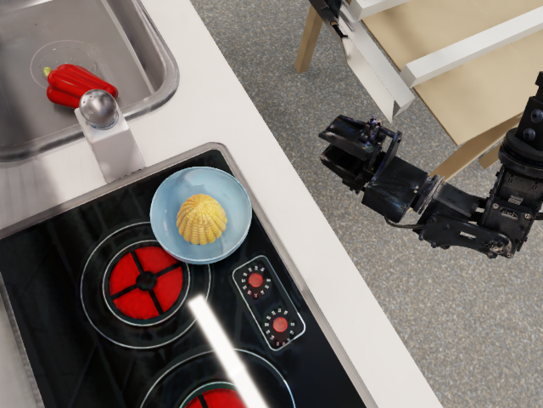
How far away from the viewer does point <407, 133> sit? 1.090 metres
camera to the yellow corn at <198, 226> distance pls 0.304 metres
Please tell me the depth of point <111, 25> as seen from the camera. 0.485 metres
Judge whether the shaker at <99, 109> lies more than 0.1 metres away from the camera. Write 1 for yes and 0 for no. 1
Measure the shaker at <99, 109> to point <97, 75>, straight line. 0.210 metres
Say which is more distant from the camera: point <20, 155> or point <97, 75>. point <97, 75>
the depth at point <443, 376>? 0.873 metres
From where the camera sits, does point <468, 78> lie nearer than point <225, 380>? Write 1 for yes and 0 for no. 0
